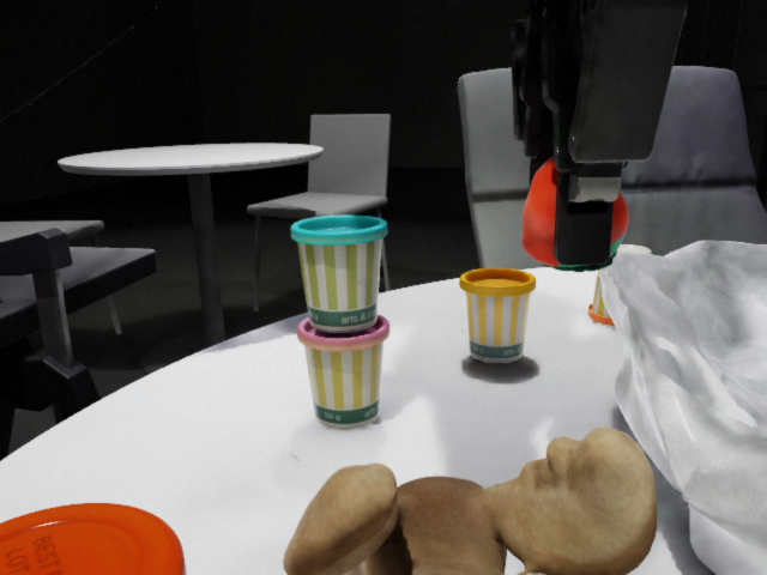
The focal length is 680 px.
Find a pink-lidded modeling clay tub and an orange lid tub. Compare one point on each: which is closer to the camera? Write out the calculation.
Pink-lidded modeling clay tub: at (330, 375), depth ~ 36.3 cm
Orange lid tub: at (491, 331), depth ~ 45.1 cm
Comparison: 36.3 < 45.1
Answer: pink-lidded modeling clay tub
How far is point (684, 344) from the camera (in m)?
0.317
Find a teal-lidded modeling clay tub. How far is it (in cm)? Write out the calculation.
Pixel: (354, 294)
Opposite edges: (304, 288), (378, 285)
Apparent span = sqrt((378 - 304)**2 + (288 - 285)**2) = 74 px
Real span ~ 3.9 cm
Distance = focal length * real span / apparent span = 680 * 3.9 / 74 = 35.8 cm
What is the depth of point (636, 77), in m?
0.223
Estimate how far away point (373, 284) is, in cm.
35.9
